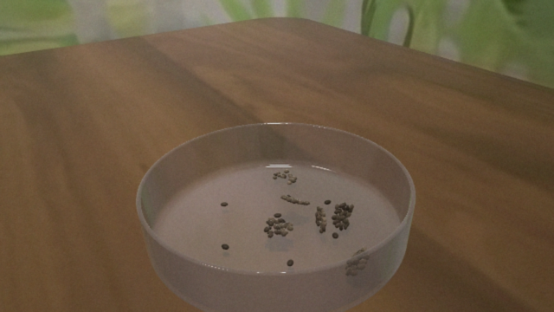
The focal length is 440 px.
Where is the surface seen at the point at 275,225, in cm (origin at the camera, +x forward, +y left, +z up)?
(14.2, 0.0, -2.3)

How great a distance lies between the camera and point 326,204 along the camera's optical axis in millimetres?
160

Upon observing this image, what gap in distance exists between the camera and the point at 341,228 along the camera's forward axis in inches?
5.82

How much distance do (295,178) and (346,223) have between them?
0.116ft

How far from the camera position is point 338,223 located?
0.478 ft

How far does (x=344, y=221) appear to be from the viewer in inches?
5.83

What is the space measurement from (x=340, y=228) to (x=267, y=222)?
0.082 feet

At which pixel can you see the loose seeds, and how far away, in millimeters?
[320,217], 146 millimeters

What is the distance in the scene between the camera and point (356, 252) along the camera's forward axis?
0.437ft

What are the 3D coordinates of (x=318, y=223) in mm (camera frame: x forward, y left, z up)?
(148, -14, -23)

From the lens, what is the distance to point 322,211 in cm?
14.3

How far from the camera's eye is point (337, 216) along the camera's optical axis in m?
0.145

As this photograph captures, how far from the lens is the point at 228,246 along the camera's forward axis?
0.460ft
